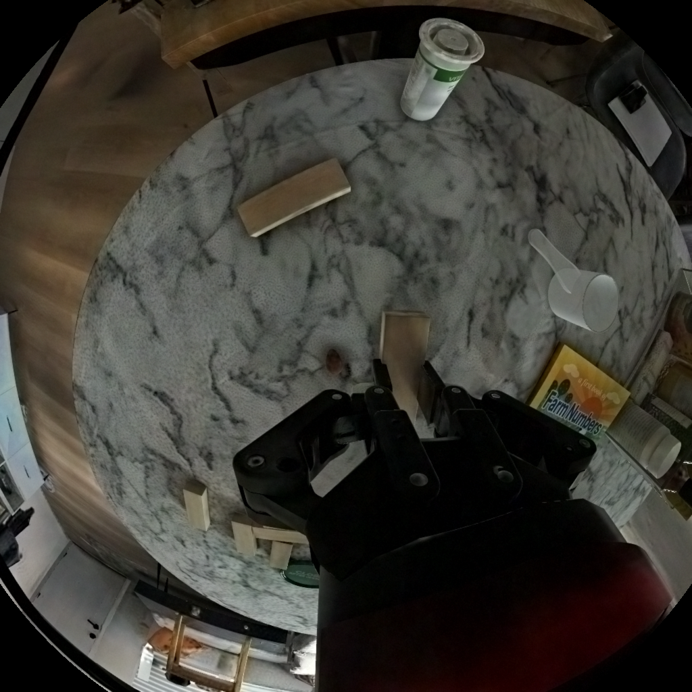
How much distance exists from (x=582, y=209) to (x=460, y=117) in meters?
0.135

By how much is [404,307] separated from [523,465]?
0.148 m

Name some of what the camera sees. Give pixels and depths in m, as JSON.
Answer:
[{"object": "wooden block", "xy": [272, 205], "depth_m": 0.172}, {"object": "small white bottle", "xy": [417, 105], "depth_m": 0.141}]

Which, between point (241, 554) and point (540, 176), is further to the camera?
point (241, 554)

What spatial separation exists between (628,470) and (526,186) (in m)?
0.468

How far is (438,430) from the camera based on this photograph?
5.05 inches

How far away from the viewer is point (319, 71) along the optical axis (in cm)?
15.0

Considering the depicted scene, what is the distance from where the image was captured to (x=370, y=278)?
202 mm

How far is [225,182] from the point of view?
7.06 inches

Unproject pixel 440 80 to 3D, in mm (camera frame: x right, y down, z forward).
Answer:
(52, -146, 105)

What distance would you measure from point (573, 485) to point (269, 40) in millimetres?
464

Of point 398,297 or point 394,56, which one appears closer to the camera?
point 398,297

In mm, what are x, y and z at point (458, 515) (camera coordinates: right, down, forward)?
(29, 44, 62)

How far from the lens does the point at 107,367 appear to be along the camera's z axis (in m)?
0.229

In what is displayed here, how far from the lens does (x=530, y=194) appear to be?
0.176 meters

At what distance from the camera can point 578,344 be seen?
0.214m

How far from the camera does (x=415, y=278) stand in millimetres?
201

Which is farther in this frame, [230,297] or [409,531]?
[230,297]
